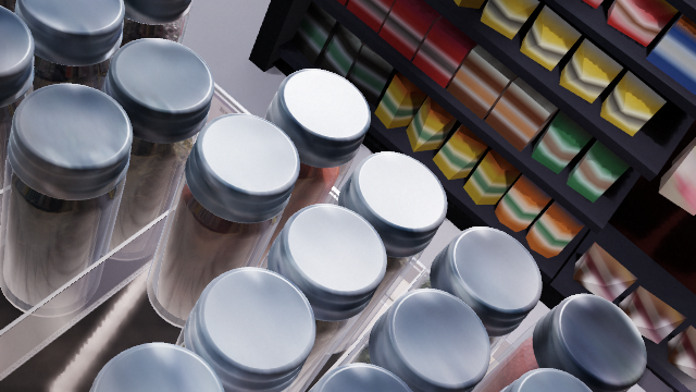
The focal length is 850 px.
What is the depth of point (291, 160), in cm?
33.0
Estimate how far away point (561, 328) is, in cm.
32.7
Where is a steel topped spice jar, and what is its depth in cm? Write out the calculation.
Pixel: (243, 161)
Endpoints: (171, 203), (268, 241)
Size in the image = √((268 - 171)² + (241 - 203)²) = 104 px
Actual size ≈ 4.2 cm
Distance = focal length × actual size / size in the image = 850 × 4.2 / 104 = 34.3 cm
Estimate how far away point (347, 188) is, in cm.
34.2
